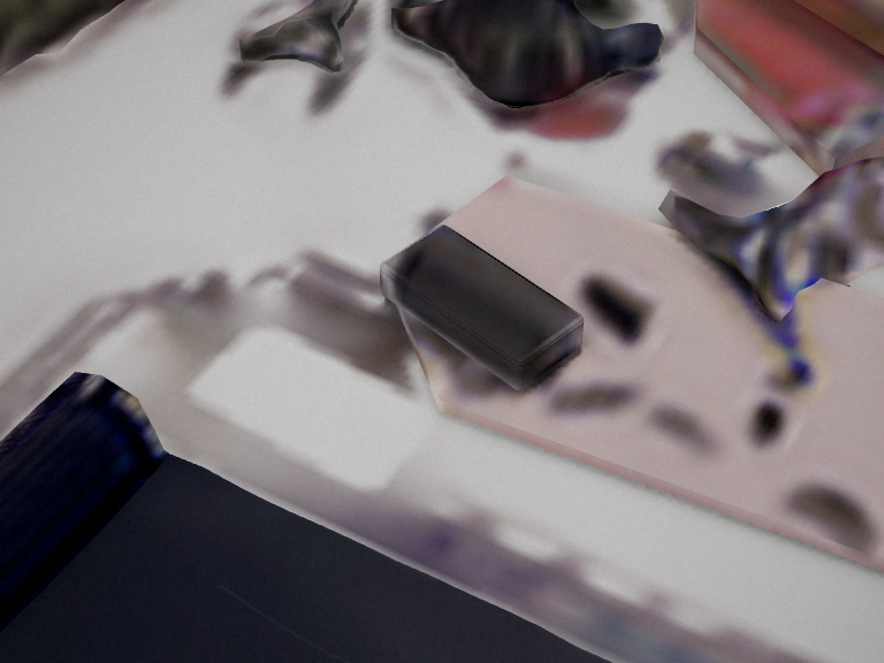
The dark grey rectangular block: how long (millimetres)?
Answer:
117
Set the gripper width for the dark grey rectangular block: how wide is it (millimetres)?
Answer:
58
Which of these two is further from the camera: the dark grey rectangular block, the dark small bag?
Answer:
dark small bag
